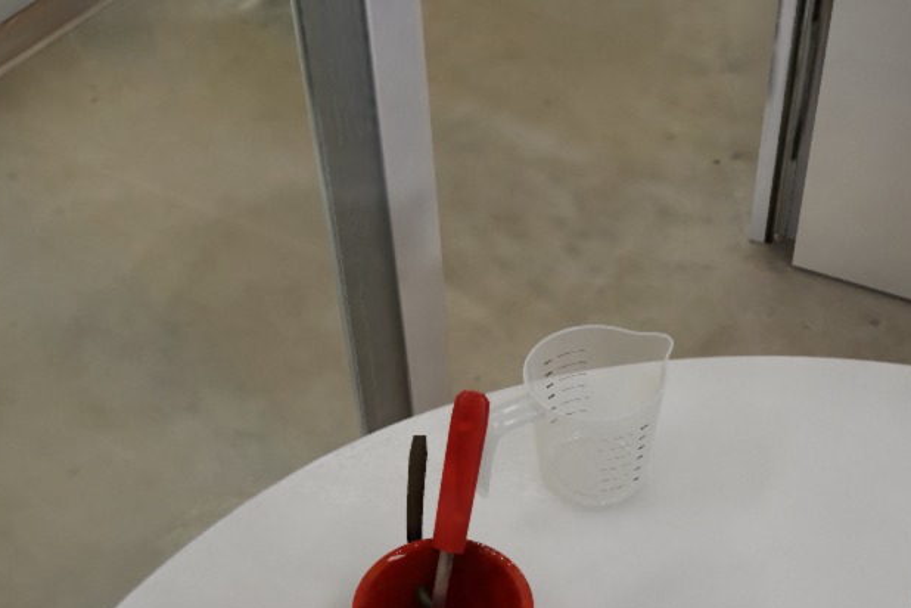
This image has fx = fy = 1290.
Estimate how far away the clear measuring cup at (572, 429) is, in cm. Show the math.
Real size: about 10.7 cm
Edge pixels: (560, 498), (591, 324)
Size in pixels = sqrt((591 - 560)^2 + (498 - 324)^2) = 177 px
Distance from the camera = focal length * real size / size in pixels = 1290 * 10.7 / 177 = 78.0 cm
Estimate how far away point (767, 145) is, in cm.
194.0
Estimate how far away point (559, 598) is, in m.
0.74
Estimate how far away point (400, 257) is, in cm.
109.7
